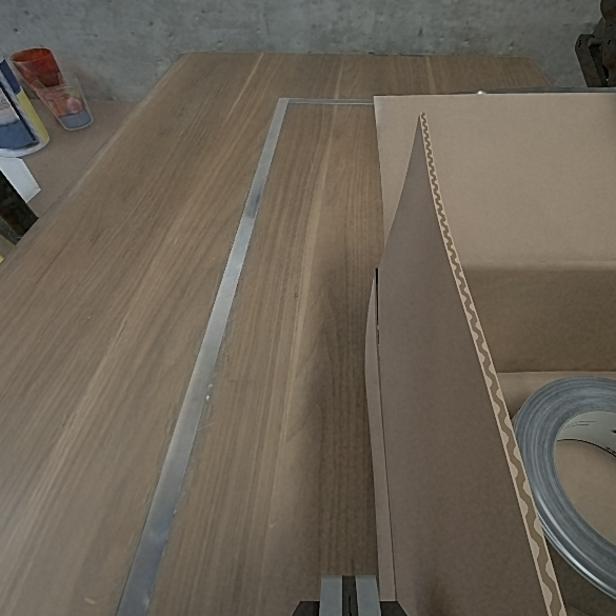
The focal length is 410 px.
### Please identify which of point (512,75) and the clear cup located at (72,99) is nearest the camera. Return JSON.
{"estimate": "point (512,75)"}

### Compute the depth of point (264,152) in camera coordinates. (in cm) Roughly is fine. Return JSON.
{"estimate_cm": 60}

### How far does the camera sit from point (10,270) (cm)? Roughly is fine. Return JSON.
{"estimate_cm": 47}

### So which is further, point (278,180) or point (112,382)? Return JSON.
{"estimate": "point (278,180)"}

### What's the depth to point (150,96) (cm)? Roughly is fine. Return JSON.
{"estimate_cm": 74}

